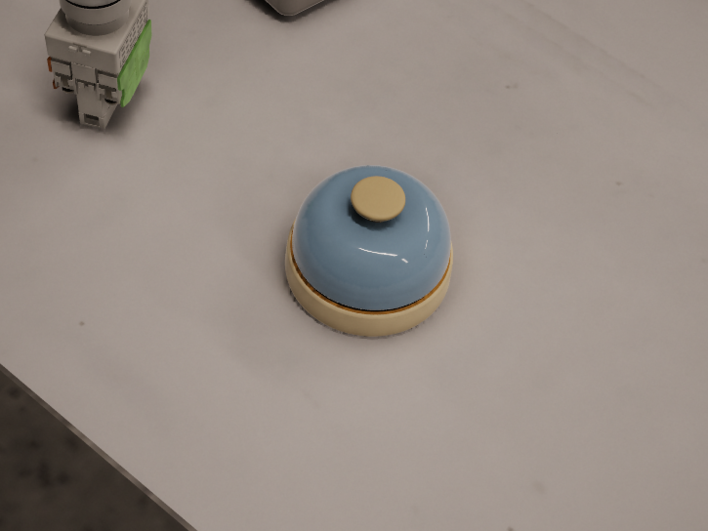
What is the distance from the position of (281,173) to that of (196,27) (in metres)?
0.090

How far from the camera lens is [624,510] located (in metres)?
0.337

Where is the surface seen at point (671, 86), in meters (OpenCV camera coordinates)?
(0.139, -0.078, 0.452)

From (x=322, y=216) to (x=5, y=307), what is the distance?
117 millimetres

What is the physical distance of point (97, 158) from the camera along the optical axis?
1.327 feet

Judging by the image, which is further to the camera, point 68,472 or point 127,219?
point 127,219

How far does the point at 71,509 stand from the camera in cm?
22.3

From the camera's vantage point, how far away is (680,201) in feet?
1.360

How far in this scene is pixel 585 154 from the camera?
0.425 meters

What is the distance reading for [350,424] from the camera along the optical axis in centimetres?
34.7

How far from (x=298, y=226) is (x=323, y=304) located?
0.093 ft

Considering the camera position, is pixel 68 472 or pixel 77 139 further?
pixel 77 139

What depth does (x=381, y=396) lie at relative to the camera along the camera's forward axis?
1.161ft

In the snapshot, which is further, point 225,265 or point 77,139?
point 77,139

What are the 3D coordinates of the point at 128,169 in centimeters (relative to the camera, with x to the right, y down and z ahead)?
(-8.8, -3.8, 40.3)

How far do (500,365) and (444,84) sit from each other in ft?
0.452

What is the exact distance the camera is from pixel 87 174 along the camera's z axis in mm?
400
